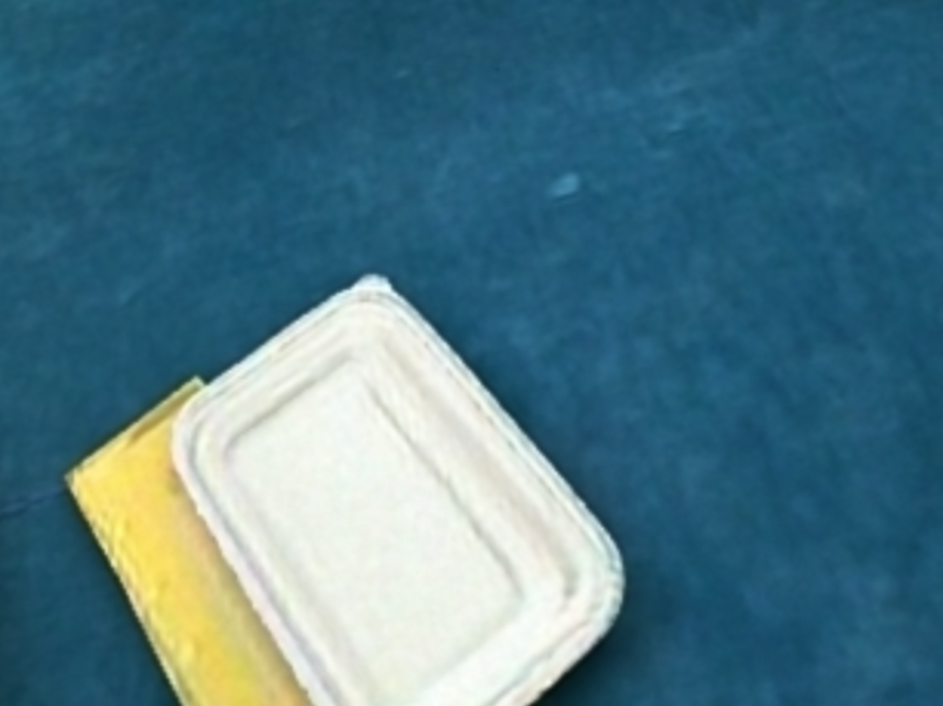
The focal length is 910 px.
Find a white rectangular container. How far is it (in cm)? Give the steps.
Position in the image: (417, 615)
Opposite edges: (265, 627), (517, 426)
Span in the image = sqrt((517 - 265)**2 + (627 - 426)**2) = 322 px
Physical span ~ 12.8 cm
Depth = focal length * physical span / span in the image = 910 * 12.8 / 322 = 36.2 cm
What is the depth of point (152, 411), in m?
0.429
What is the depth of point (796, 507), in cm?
38.9
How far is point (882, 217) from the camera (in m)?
0.451
